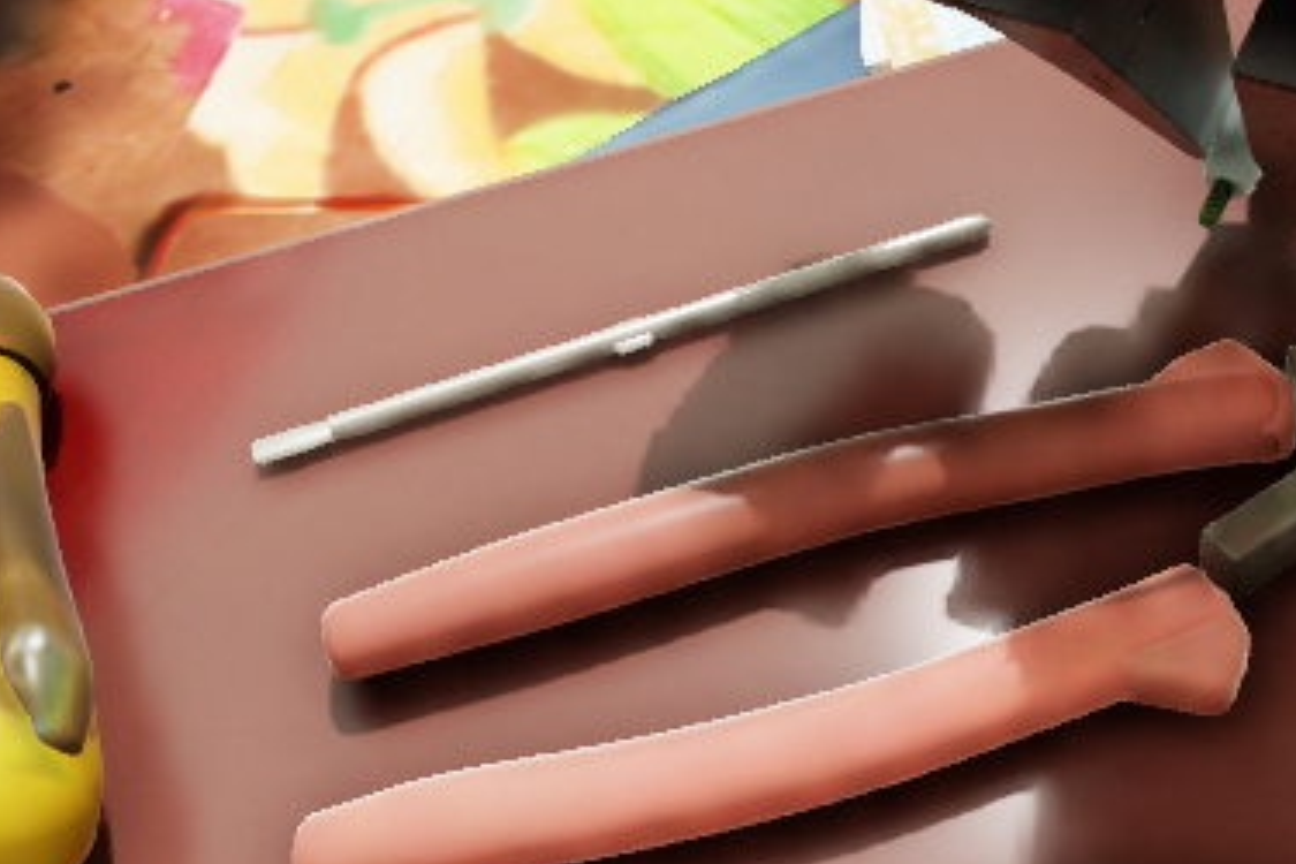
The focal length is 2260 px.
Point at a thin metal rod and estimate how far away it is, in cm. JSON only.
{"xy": [751, 298], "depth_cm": 39.6}
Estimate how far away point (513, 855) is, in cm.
31.8
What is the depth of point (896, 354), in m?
0.389
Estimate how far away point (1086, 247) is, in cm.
40.2
